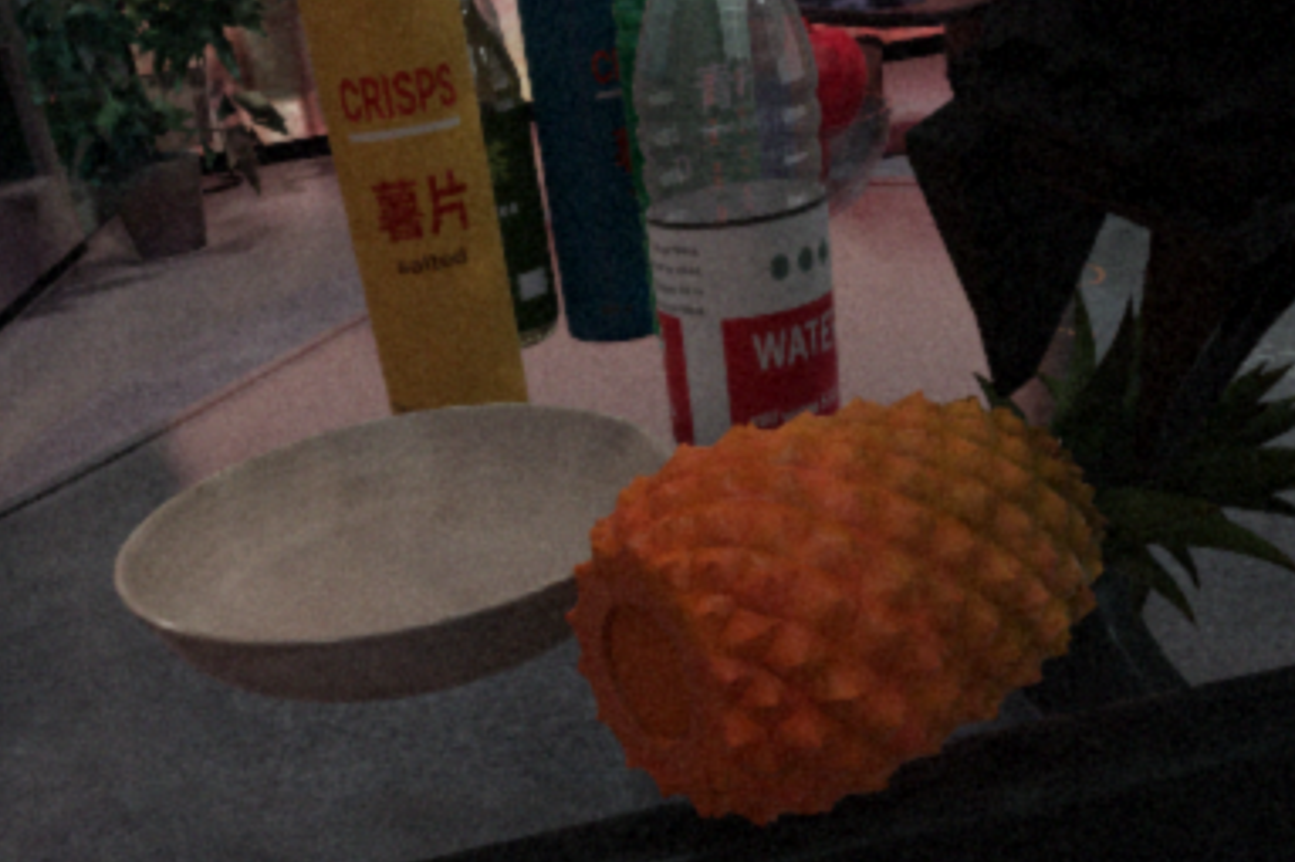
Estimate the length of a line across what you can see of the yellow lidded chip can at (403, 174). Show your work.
Real size ≈ 6.4 cm
Edges: (338, 186), (486, 160)
Size in pixels = √((486 − 338)² + (186 − 160)²) = 150 px
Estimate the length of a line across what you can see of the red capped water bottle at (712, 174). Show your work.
Real size ≈ 5.8 cm
Edges: (646, 182), (821, 163)
Size in pixels = √((821 − 646)² + (182 − 163)²) = 176 px
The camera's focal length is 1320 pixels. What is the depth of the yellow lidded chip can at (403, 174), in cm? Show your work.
Distance = focal length × real size / size in pixels = 1320 × 6.4 / 150 = 56.3 cm
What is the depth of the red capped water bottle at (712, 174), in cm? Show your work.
Distance = focal length × real size / size in pixels = 1320 × 5.8 / 176 = 43.5 cm
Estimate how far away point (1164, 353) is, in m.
0.298
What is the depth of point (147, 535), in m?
0.463
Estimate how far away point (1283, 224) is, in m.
0.266
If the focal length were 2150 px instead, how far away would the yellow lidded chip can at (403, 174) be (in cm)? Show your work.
Distance = focal length × real size / size in pixels = 2150 × 6.4 / 150 = 91.7 cm
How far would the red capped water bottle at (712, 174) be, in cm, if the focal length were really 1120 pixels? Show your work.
Distance = focal length × real size / size in pixels = 1120 × 5.8 / 176 = 36.9 cm
